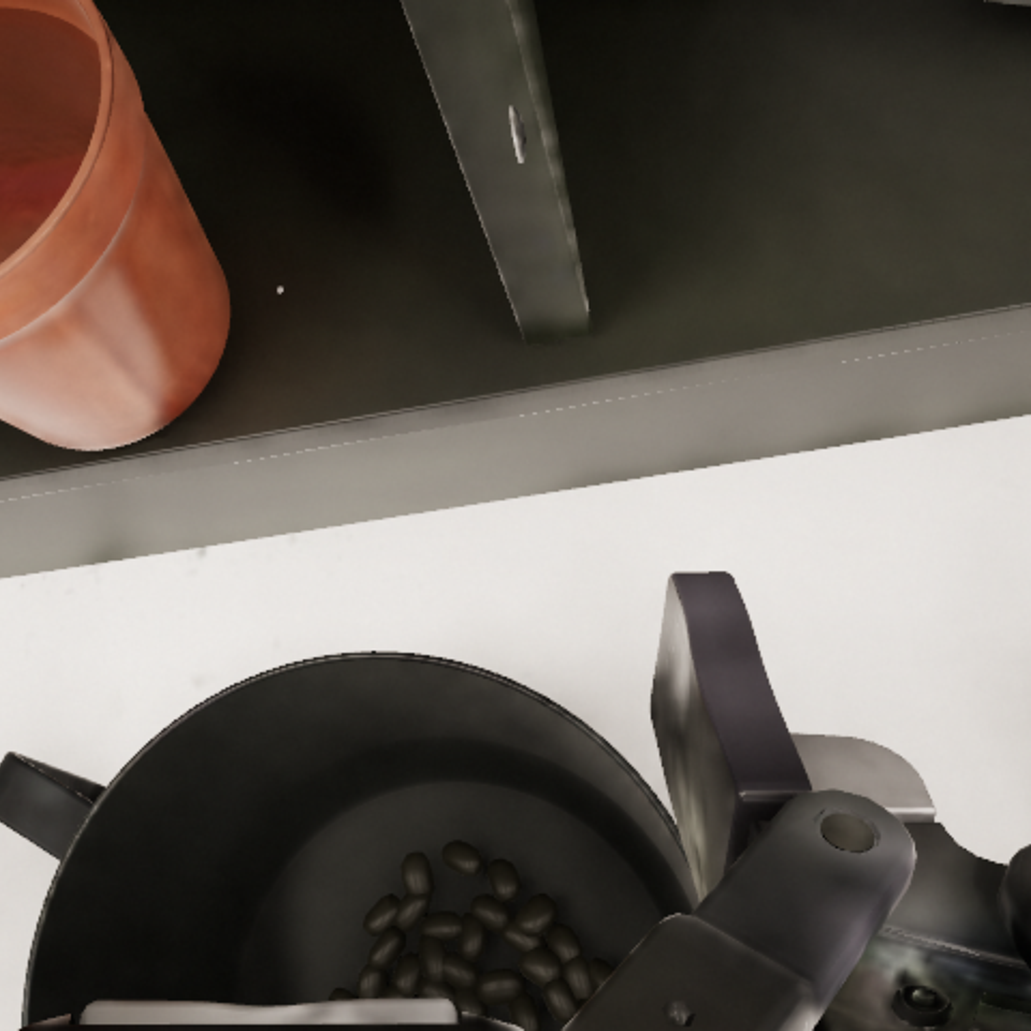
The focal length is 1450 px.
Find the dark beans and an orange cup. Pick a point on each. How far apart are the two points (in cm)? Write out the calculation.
Dark beans: pixel (531, 959), depth ≈ 31.9 cm
Orange cup: pixel (11, 209), depth ≈ 31.1 cm
Difference in the image plane ≈ 19.9 cm
Depth difference = 31.9 - 31.1 = 0.8 cm
Total distance = √(difference in the image plane² + depth difference²) = √(19.9² + 0.8²) = 19.9 cm
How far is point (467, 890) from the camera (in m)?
0.33
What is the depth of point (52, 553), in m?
0.38
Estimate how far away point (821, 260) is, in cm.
28.0
